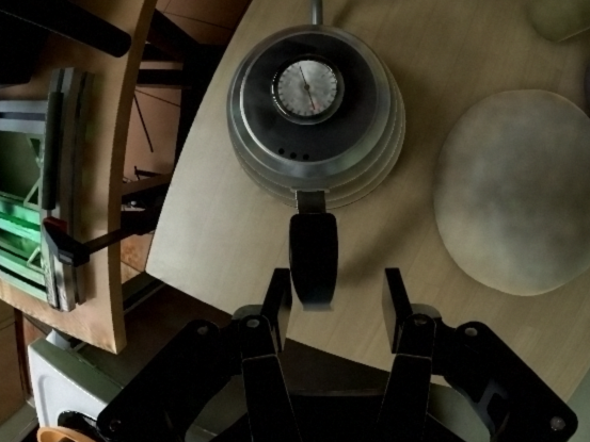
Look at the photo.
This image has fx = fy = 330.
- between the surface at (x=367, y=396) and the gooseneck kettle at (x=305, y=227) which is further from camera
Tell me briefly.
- The gooseneck kettle at (x=305, y=227) is the farther one.
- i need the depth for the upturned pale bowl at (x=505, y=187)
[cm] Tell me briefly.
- 19.0 centimeters.
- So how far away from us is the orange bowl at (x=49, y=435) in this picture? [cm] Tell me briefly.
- I'd estimate 34.2 centimeters.
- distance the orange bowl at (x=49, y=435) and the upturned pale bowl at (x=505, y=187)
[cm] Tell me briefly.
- About 66.7 centimeters, straight-line.
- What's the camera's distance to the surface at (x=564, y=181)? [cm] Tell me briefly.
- That's 17.4 centimeters.
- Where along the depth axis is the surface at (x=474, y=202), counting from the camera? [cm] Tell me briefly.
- About 20.9 centimeters.
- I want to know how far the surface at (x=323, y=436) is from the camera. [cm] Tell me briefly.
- Estimated at 7.3 centimeters.
